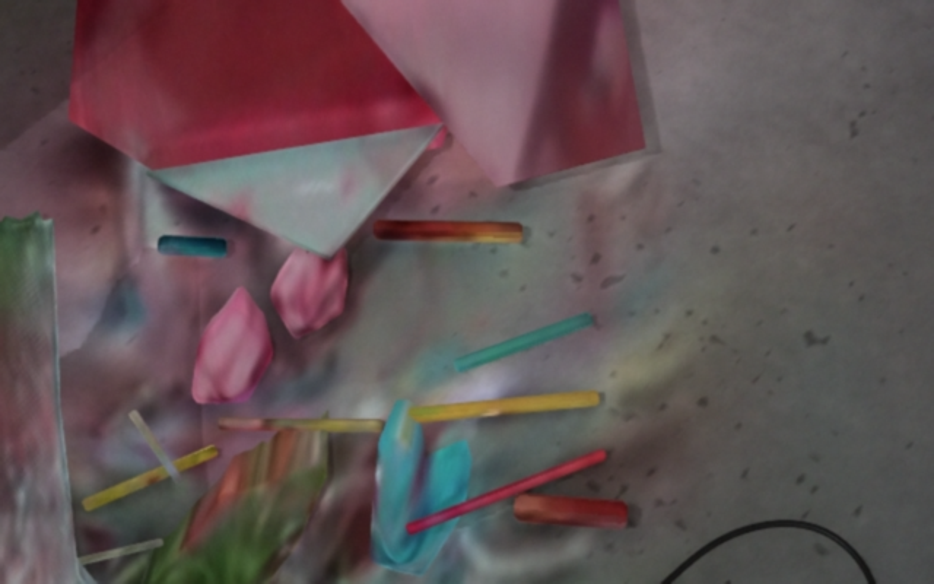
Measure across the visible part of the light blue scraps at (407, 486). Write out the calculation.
Actual size ≈ 5.1 cm
Endpoints: (375, 482), (466, 495)
Size in the image = sqrt((466 - 375)^2 + (495 - 482)^2) = 92 px
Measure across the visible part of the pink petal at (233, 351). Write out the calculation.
Actual size ≈ 4.0 cm
Endpoints: (203, 334), (265, 369)
Size in the image = sqrt((265 - 203)^2 + (369 - 334)^2) = 71 px
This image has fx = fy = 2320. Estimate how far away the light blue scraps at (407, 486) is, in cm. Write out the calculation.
Distance = focal length * actual size / size in the image = 2320 * 5.1 / 92 = 128.6 cm
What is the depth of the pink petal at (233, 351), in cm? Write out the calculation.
Distance = focal length * actual size / size in the image = 2320 * 4.0 / 71 = 130.7 cm
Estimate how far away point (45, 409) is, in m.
1.161
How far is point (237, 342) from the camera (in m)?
1.289
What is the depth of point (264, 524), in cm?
121.9
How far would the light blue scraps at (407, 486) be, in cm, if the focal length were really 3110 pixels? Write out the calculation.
Distance = focal length * actual size / size in the image = 3110 * 5.1 / 92 = 172.4 cm
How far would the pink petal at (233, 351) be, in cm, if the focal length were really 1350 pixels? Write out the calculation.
Distance = focal length * actual size / size in the image = 1350 * 4.0 / 71 = 76.1 cm
